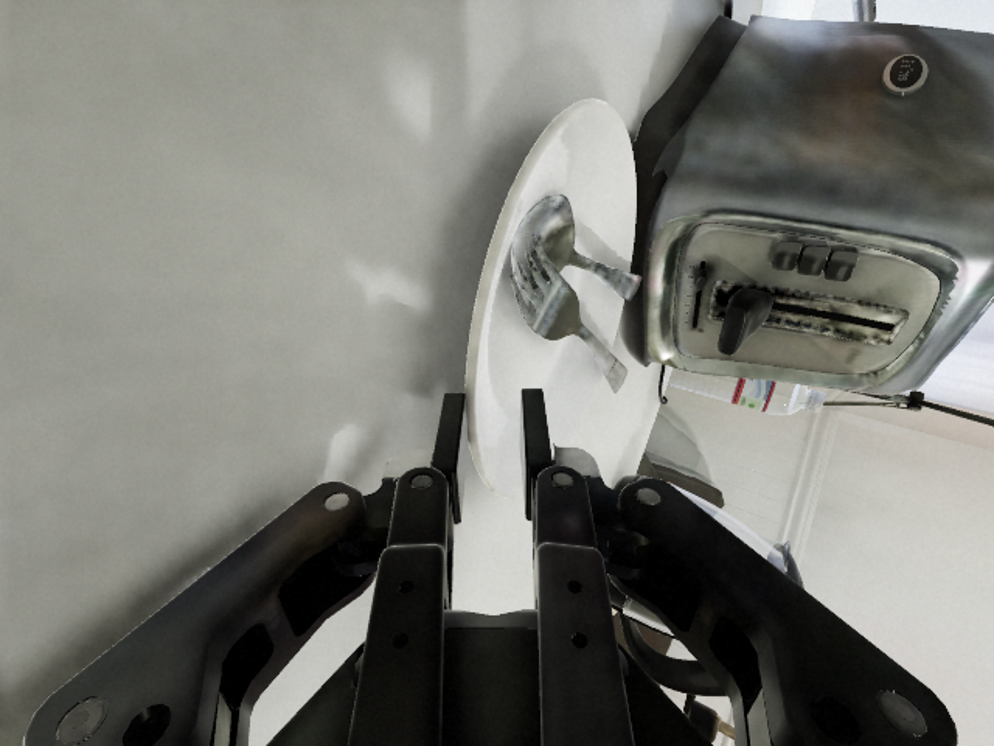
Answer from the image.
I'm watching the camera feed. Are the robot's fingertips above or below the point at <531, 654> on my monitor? In the shot, the robot's fingertips are above the point at <531, 654>.
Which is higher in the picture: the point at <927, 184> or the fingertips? In the picture, the point at <927, 184> appears higher than the fingertips.
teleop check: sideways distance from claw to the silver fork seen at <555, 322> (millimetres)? 28 mm right, more or less.
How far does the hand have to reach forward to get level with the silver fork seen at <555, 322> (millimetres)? 69 mm forward.
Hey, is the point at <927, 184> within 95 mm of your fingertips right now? Nope.
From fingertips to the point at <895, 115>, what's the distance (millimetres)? roughly 269 mm
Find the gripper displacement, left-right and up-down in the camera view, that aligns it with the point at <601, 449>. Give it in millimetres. 102 mm right and 199 mm down to line up with the point at <601, 449>.
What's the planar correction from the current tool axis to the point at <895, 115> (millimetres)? The in-plane displacement from the gripper axis to the point at <895, 115> amounts to 208 mm right and 82 mm up.
